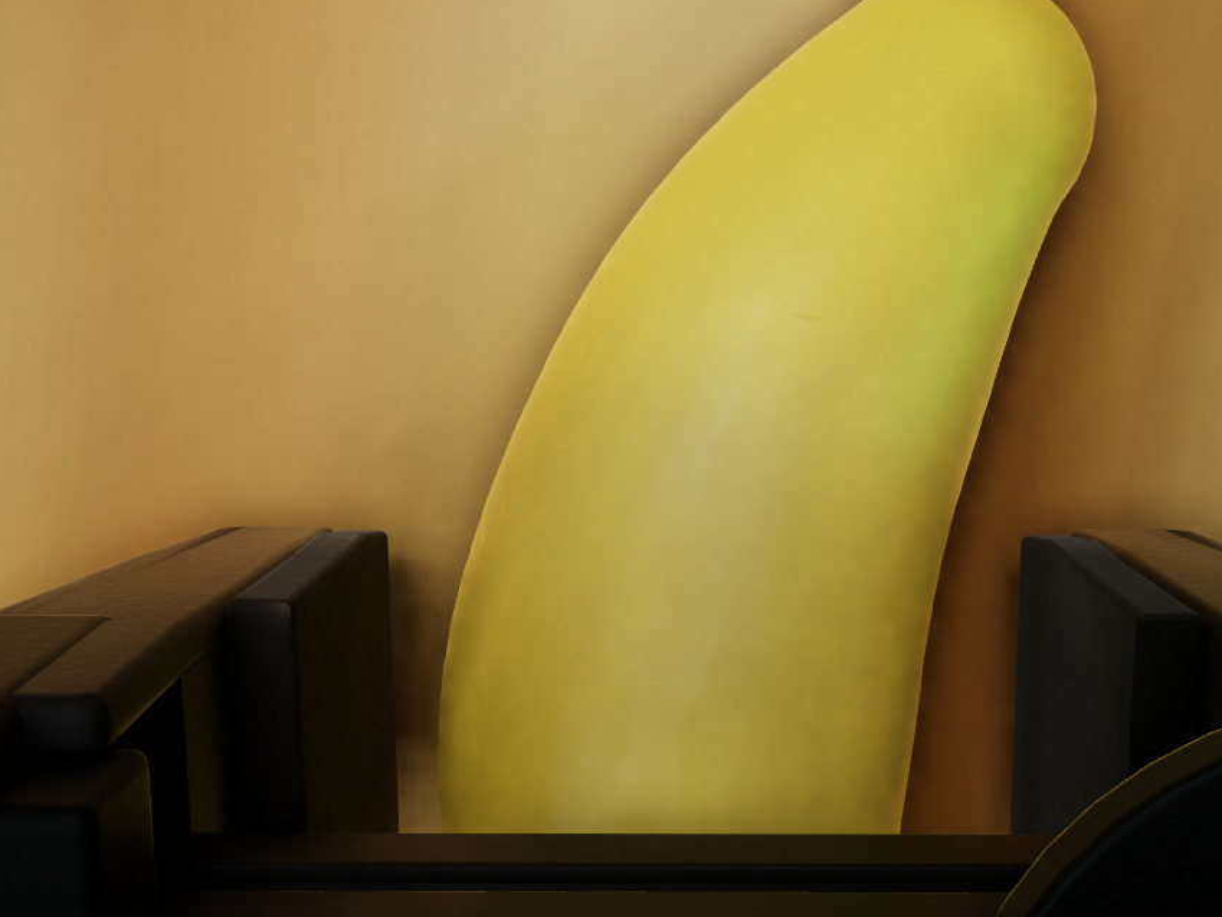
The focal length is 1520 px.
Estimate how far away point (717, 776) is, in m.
0.09
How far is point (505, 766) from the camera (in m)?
0.09
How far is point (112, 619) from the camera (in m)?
0.08
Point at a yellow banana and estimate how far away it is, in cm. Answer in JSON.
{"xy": [716, 634], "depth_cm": 8.9}
